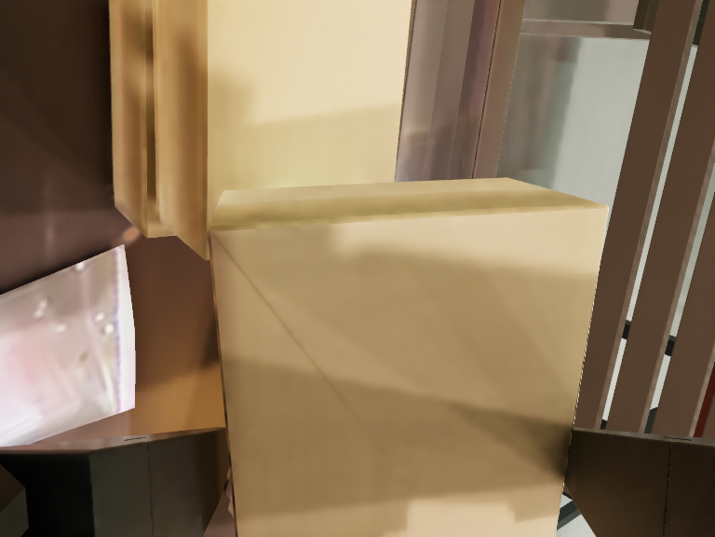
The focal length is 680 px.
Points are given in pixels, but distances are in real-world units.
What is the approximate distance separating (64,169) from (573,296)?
0.210m

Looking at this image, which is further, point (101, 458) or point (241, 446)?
point (241, 446)

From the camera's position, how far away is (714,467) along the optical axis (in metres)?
0.110

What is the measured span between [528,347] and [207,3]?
0.412 ft

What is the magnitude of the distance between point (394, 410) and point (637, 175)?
69.0cm

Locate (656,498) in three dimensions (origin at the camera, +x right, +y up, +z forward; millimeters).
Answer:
(56, -43, 127)

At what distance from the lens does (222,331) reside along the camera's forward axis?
0.131m

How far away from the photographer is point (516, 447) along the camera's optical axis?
16.1 centimetres

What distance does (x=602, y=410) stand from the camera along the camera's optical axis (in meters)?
0.830

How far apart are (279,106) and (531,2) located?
1.143m

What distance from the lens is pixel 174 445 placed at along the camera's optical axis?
0.441 ft

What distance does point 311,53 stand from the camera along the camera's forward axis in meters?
0.215

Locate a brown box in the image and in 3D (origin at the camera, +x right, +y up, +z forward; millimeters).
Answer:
(443,393), at (19, -28, 150)

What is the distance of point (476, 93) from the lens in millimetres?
847

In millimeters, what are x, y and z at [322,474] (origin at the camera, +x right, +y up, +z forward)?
(-8, -45, 150)

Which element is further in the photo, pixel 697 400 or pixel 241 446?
pixel 697 400

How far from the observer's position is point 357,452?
0.493ft

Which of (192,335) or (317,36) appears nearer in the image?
(317,36)
